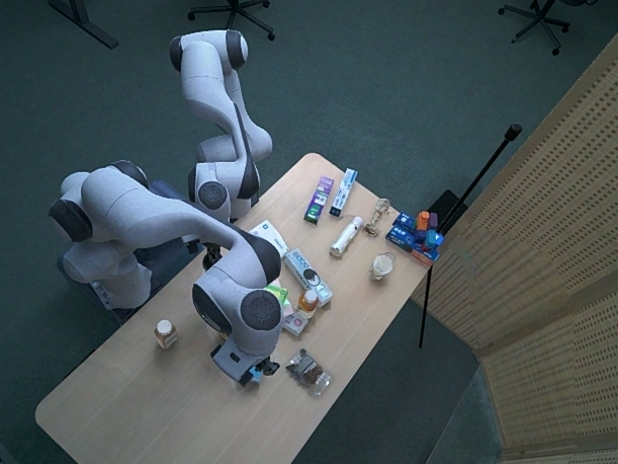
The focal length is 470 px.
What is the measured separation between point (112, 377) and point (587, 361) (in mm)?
1673

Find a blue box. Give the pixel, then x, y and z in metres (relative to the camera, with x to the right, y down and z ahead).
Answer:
(400, 233), at (0.361, 0.006, 1.849)

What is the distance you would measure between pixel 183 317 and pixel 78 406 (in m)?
0.402

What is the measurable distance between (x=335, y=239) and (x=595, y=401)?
111.8 centimetres

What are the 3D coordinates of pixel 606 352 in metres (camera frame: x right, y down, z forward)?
(1.053, 0.424, 1.638)

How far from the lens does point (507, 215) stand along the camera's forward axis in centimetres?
174.3

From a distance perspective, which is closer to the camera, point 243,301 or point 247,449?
point 243,301

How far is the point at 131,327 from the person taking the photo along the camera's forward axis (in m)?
1.567

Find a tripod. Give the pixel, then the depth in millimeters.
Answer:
(512, 132), 1422 millimeters

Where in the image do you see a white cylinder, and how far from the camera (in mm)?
(351, 228), 1834 mm

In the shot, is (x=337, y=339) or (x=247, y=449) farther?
(x=337, y=339)

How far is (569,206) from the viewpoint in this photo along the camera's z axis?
60.62 inches

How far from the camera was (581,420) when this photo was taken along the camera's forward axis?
175.1 cm

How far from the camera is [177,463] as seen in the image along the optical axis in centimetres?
139.6

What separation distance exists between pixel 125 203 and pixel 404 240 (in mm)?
1196

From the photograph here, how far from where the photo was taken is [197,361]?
1547 millimetres

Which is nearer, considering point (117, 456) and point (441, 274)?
point (117, 456)

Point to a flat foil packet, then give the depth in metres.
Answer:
[316, 382], 1.555 metres

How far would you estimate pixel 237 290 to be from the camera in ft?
2.626

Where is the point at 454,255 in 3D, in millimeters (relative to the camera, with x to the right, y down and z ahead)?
(655, 107, 2093)

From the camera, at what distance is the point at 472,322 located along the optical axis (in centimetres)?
233.2
